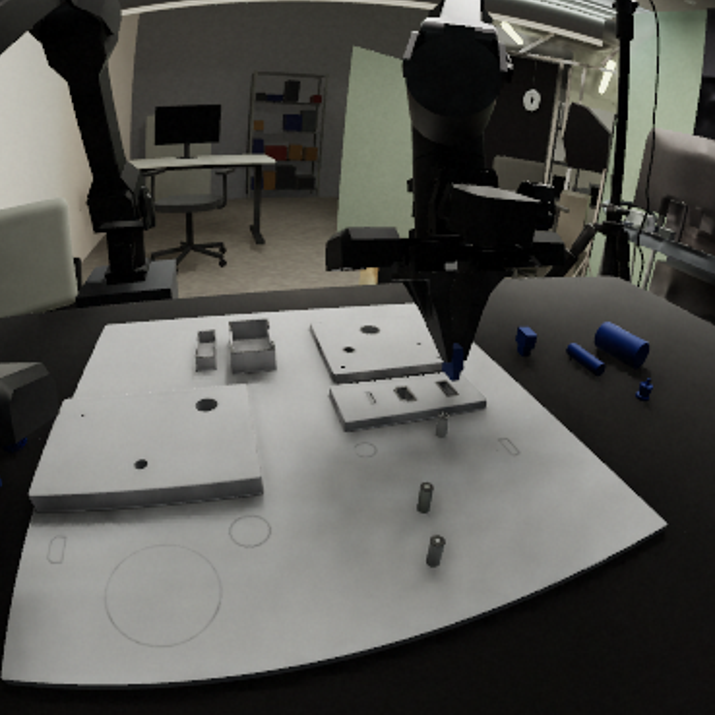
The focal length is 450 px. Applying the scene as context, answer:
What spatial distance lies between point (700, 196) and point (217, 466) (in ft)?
6.511

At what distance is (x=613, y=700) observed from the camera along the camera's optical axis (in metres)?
0.143

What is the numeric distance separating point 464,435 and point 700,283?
1.630 meters

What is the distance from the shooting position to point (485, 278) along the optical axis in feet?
1.036

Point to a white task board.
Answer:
(256, 560)

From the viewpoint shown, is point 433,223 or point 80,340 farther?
point 80,340

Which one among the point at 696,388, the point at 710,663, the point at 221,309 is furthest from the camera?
the point at 221,309

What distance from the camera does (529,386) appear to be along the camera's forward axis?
1.298ft

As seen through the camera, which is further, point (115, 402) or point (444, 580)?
point (115, 402)

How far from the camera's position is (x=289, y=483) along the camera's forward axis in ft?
0.893

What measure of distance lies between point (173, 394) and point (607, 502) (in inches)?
12.40

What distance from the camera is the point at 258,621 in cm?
18.7

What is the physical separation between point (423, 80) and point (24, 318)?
1.740 feet

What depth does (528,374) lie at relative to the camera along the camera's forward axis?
0.415m

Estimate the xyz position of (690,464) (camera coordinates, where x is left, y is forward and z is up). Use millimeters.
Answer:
(-265, 289, -92)

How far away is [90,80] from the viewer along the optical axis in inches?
13.97

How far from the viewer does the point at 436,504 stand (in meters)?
0.260

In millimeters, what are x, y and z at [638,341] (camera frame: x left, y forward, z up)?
(-298, 418, 14)

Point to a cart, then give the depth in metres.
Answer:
(683, 252), 1.328 metres
